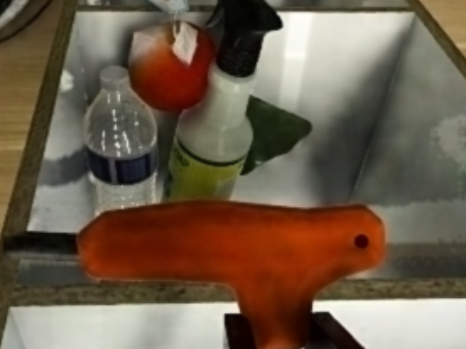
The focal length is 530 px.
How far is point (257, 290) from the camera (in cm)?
15.5
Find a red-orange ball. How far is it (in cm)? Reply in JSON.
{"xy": [171, 69], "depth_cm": 41.1}
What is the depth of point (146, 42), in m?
0.416
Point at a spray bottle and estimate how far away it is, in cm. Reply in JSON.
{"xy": [208, 162], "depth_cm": 45.9}
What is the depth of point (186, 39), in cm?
38.9
